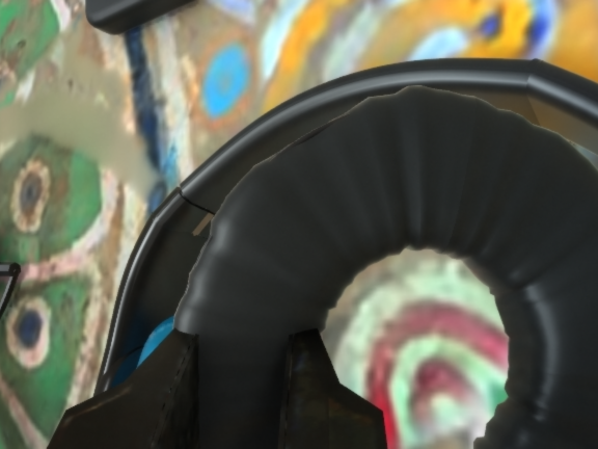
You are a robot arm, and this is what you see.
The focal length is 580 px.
Q1. What's the distance to the spot at (577,106) from the camera position?
Options: 12.2 cm | 23.0 cm
A1. 12.2 cm

Q2. What's the distance to the spot at (355,160) from the camera position?
Options: 2.2 cm | 4.4 cm | 8.7 cm | 17.2 cm
A2. 8.7 cm

Q3. What's the distance to the spot at (245,437) from the camera position?
Options: 39.9 cm | 4.0 cm | 18.5 cm | 8.6 cm
A3. 8.6 cm

Q4. What's the distance to the spot at (535,212) from the camera position?
Options: 5.4 cm | 8.6 cm
A4. 8.6 cm

Q5. What's the distance to the spot at (158,432) from the camera position?
Options: 11.2 cm | 6.5 cm | 19.4 cm
A5. 6.5 cm

Q6. What's the distance to the spot at (194,383) from the camera position?
Options: 13.8 cm | 8.2 cm
A6. 8.2 cm

Q7. what is distance of the spot at (452,102) to the camera
Options: 8.8 cm | 4.1 cm | 18.7 cm
A7. 8.8 cm

Q8. Compute the norm of the vector from the spot at (535,212) to the spot at (355,160).
Options: 4.5 cm | 2.8 cm
A8. 2.8 cm

